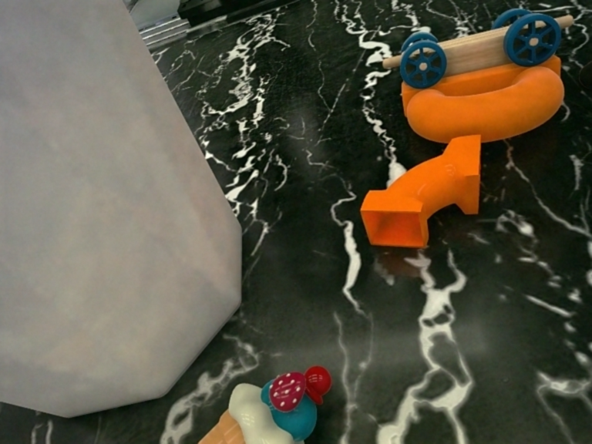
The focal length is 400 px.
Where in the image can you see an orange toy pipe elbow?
[449, 174]

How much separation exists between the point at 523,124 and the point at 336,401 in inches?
7.10

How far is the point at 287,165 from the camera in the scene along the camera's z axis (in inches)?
12.30

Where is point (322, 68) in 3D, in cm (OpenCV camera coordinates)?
(2.6, -14.9, 39.0)

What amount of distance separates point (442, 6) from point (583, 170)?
0.25 m

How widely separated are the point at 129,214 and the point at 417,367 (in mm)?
143

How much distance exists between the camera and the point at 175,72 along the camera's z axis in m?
0.50

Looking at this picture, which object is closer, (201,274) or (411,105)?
(201,274)

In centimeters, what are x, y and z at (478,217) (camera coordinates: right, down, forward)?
(10.3, -0.2, 22.7)

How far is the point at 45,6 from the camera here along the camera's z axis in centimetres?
11.9

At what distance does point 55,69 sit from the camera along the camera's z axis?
0.402 feet

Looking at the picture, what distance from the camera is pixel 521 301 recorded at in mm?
191

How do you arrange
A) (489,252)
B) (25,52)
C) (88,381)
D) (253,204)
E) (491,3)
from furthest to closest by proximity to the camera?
1. (491,3)
2. (253,204)
3. (489,252)
4. (88,381)
5. (25,52)

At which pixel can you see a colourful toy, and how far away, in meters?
(468, 91), 0.267 meters

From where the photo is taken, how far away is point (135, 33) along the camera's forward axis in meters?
0.16

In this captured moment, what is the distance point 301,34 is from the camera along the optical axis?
0.45m

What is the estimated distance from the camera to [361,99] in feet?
1.10

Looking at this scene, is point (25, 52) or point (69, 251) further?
point (69, 251)

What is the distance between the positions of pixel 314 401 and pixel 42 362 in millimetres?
111
